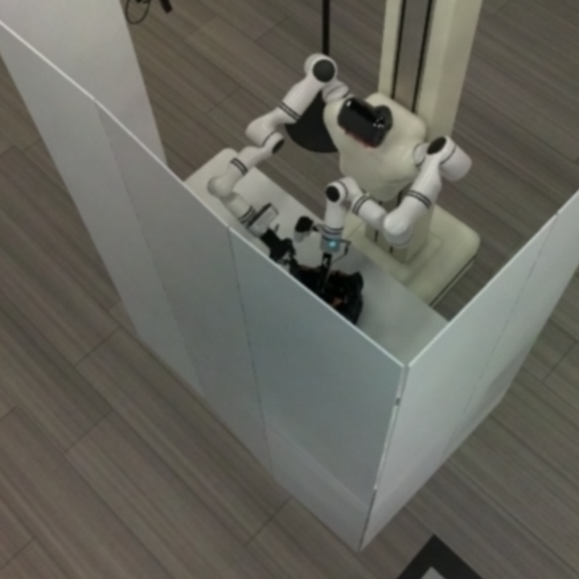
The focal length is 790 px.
Input: Can you measure the surface at (x=349, y=118) to the surface at (x=397, y=98)?
Output: 0.23 metres
Input: Can you measure the surface at (x=454, y=61) to the surface at (x=356, y=283)?
Output: 0.72 metres
Input: Can you measure the surface at (x=324, y=263) to the surface at (x=356, y=109)?
Output: 0.44 metres
Input: From this vantage point, how far off is the surface at (x=447, y=148)?
Output: 2.06 metres
Input: How far into the scene is the surface at (x=454, y=61), counting from the camera?
Output: 2.08 metres
Input: depth of the surface at (x=324, y=263)
Output: 2.22 metres
